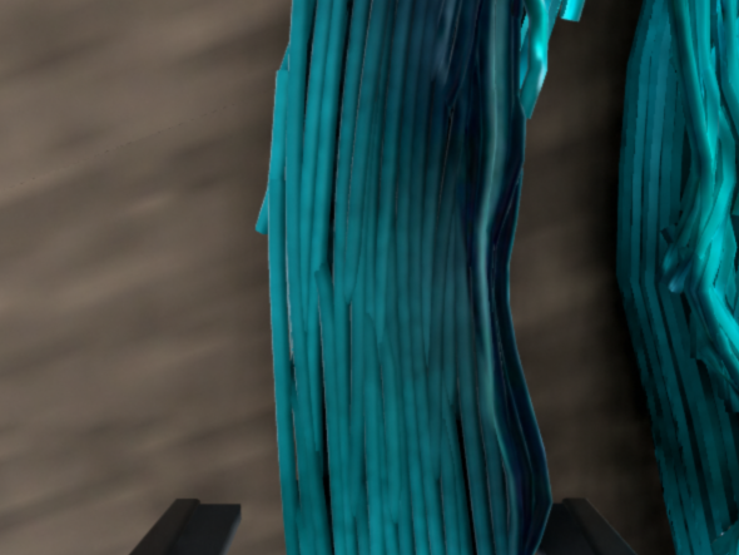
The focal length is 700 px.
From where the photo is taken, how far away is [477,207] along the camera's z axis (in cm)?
10.6

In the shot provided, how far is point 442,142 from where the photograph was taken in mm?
106

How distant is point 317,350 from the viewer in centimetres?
11.0

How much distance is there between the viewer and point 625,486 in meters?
0.150

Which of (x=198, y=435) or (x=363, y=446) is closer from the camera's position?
(x=363, y=446)

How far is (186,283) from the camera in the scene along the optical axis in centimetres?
14.5

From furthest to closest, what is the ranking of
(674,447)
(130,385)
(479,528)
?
(130,385), (674,447), (479,528)

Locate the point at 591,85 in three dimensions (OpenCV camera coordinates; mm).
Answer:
(44, -38, 140)

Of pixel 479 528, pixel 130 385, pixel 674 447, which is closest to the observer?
pixel 479 528

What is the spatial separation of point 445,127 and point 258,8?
55 mm

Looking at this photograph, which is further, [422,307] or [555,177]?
[555,177]

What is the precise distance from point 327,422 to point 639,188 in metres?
0.068

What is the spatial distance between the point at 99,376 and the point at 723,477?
121 mm

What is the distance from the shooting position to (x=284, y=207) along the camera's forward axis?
108 mm

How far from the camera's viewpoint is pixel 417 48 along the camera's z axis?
0.347 ft

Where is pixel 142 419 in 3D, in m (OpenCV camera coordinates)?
(-0.049, 0.030, 0.149)

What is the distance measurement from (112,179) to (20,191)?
19 mm

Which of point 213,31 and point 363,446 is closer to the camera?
point 363,446

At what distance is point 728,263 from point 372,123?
59mm

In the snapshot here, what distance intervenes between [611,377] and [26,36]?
13.7 centimetres

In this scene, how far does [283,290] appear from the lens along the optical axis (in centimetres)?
10.9

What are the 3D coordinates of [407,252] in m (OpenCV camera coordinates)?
(0.006, -0.004, 0.107)

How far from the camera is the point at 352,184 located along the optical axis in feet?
0.346
